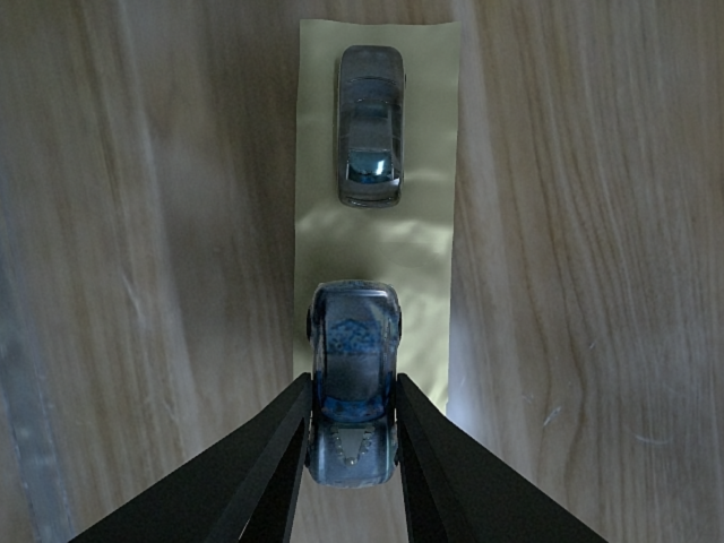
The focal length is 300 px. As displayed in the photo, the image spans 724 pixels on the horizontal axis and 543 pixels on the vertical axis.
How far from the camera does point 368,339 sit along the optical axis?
98 millimetres

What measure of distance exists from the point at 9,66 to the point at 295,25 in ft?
0.474

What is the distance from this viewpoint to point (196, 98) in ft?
0.522

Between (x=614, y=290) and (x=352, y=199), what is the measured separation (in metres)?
0.149

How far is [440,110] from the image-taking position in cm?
15.2

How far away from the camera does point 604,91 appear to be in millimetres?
152

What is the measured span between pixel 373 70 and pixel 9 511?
0.294m

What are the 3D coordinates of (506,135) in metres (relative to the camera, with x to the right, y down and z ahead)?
(0.076, -0.071, 0.155)

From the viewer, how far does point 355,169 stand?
0.432 ft

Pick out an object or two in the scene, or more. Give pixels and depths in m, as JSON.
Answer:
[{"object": "blue grey toy car", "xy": [367, 316], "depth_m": 0.100}, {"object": "yellow-beige sheet", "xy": [388, 250], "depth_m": 0.155}, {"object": "dark grey toy car", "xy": [369, 77], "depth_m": 0.132}]

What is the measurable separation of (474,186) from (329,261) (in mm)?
86

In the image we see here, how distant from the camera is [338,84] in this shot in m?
0.137

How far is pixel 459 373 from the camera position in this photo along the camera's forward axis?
16.2cm

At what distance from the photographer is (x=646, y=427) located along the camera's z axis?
16.0 centimetres

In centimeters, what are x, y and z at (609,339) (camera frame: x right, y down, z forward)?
(13.5, 3.7, 15.8)
